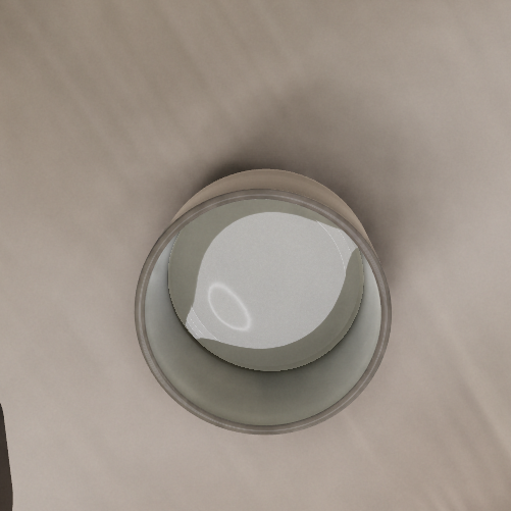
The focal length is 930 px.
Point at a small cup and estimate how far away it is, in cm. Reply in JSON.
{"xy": [240, 268], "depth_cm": 23.6}
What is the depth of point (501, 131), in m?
0.24
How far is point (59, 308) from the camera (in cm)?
25.0
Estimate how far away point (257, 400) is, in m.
0.23
